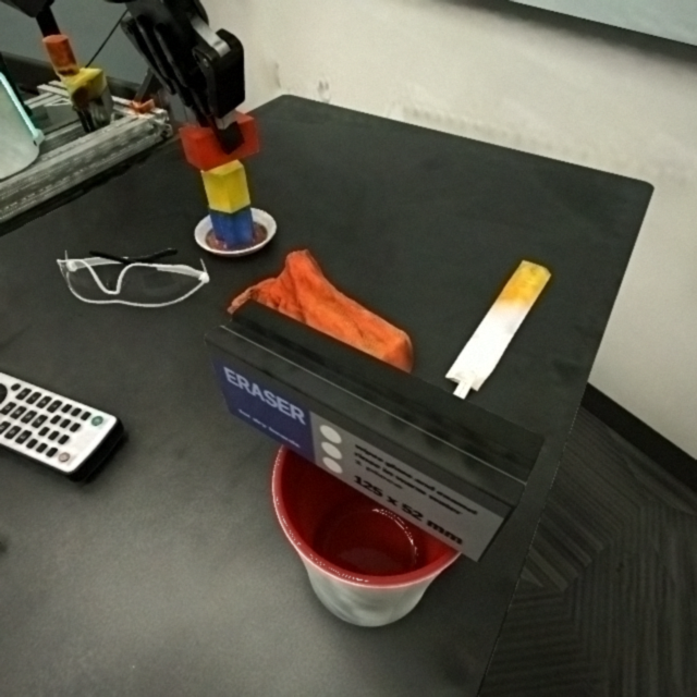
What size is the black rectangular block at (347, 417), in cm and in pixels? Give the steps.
True size ≈ 12.4 cm
Opposite edges: (207, 347), (519, 503)
Size in pixels = sqrt((519 - 207)^2 + (503 - 347)^2) = 349 px
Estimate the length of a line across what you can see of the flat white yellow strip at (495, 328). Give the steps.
True size ≈ 3.0 cm
Opposite edges: (483, 320), (511, 338)
Size in pixels = sqrt((511 - 483)^2 + (338 - 320)^2) = 33 px
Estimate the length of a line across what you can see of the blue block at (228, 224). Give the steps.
True size ≈ 4.2 cm
Opposite edges: (213, 228), (252, 220)
Size in pixels = sqrt((252 - 213)^2 + (228 - 220)^2) = 40 px
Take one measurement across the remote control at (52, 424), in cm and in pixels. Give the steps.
True size ≈ 5.4 cm
Opposite edges: (37, 465), (64, 395)
Size in pixels = sqrt((64 - 37)^2 + (465 - 395)^2) = 75 px
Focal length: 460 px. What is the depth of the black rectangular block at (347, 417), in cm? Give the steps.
Depth = focal length * true size / size in pixels = 460 * 12.4 / 349 = 16.3 cm
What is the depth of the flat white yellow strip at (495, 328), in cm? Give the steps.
Depth = focal length * true size / size in pixels = 460 * 3.0 / 33 = 41.8 cm
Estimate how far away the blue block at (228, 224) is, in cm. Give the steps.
Depth = focal length * true size / size in pixels = 460 * 4.2 / 40 = 48.3 cm
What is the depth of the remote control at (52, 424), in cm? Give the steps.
Depth = focal length * true size / size in pixels = 460 * 5.4 / 75 = 33.1 cm
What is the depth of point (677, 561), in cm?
106.0
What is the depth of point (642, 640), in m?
0.956
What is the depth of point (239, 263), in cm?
47.7
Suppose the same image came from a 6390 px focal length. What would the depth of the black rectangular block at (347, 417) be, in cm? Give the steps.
Depth = focal length * true size / size in pixels = 6390 * 12.4 / 349 = 227.0 cm
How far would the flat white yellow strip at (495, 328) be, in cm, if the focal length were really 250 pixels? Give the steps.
Depth = focal length * true size / size in pixels = 250 * 3.0 / 33 = 22.7 cm
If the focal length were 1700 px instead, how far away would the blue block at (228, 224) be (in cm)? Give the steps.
Depth = focal length * true size / size in pixels = 1700 * 4.2 / 40 = 178.5 cm
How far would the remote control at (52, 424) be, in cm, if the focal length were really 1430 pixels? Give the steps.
Depth = focal length * true size / size in pixels = 1430 * 5.4 / 75 = 103.0 cm
